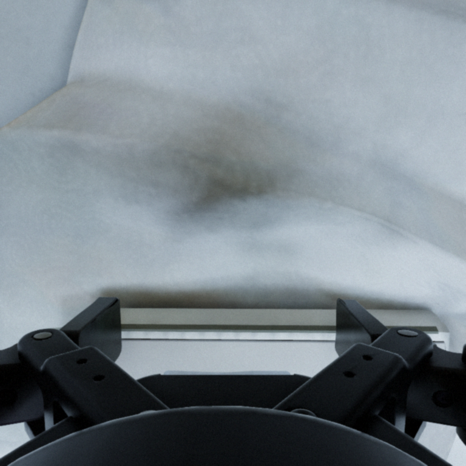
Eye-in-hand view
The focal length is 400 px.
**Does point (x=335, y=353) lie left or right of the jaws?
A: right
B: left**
A

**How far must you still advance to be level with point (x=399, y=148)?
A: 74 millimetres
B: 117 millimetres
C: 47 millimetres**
C

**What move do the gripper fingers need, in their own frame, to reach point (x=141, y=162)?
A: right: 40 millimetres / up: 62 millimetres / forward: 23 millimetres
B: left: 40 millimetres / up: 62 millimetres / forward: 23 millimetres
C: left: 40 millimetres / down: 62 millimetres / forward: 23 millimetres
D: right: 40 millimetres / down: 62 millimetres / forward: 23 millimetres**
B

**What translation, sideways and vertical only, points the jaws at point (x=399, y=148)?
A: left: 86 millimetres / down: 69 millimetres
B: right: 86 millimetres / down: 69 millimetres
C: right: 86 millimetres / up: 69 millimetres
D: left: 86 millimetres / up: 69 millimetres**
C

